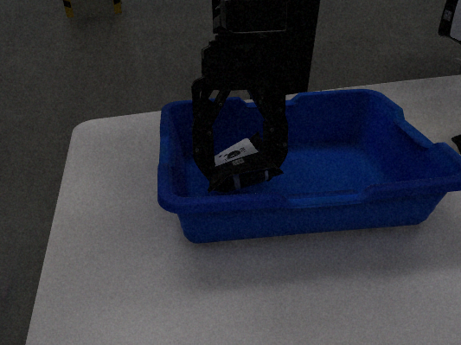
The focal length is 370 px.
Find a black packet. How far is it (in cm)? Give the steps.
Location: (252, 169)
Opposite edges: (209, 186), (264, 155)
Span in pixels = sqrt((264 - 209)**2 + (186 - 155)**2) = 63 px
True span ~ 7.4 cm
Depth = focal length * true span / span in pixels = 370 * 7.4 / 63 = 43.5 cm
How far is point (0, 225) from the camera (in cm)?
157.7
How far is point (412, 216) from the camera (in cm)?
39.8
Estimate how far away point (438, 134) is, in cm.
58.2
